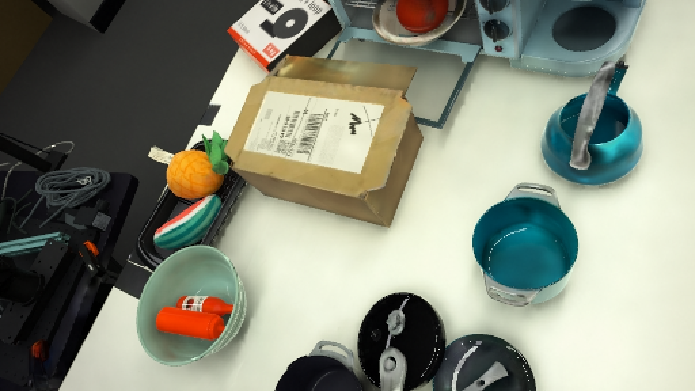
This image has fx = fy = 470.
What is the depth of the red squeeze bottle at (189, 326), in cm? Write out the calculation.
Actual span ≈ 3.5 cm
Edge pixels: (188, 336), (192, 311)
Span in pixels = √((192 - 188)² + (336 - 311)²) = 25 px
Depth = focal length · actual span / span in pixels = 470 · 3.5 / 25 = 65.8 cm
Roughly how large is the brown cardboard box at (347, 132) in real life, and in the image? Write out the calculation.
Actual span ≈ 27.9 cm
Edge pixels: (242, 105), (417, 151)
Span in pixels = √((417 - 242)² + (151 - 105)²) = 181 px
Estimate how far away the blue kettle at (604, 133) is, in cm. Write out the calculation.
Actual span ≈ 11.3 cm
Edge pixels: (571, 99), (635, 165)
Span in pixels = √((635 - 571)² + (165 - 99)²) = 92 px
Depth = focal length · actual span / span in pixels = 470 · 11.3 / 92 = 57.7 cm
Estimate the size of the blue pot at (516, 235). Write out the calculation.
Actual span ≈ 13.1 cm
Edge pixels: (508, 194), (545, 301)
Span in pixels = √((545 - 508)² + (301 - 194)²) = 113 px
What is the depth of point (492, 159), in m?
0.677
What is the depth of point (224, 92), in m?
0.941
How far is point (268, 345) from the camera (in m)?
0.679
